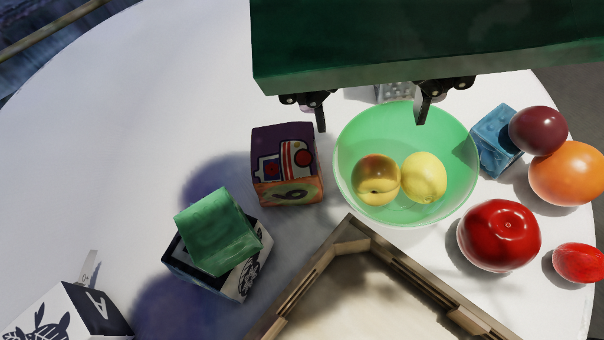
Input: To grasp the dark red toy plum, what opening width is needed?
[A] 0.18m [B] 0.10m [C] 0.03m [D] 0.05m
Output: [D] 0.05m
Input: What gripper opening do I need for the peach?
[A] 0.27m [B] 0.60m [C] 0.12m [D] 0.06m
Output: [D] 0.06m
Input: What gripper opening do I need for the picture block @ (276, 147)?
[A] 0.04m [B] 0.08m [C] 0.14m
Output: [B] 0.08m
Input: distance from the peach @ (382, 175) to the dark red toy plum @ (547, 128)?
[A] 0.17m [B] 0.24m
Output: [A] 0.17m
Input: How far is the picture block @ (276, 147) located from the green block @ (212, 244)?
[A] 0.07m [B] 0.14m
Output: [B] 0.14m
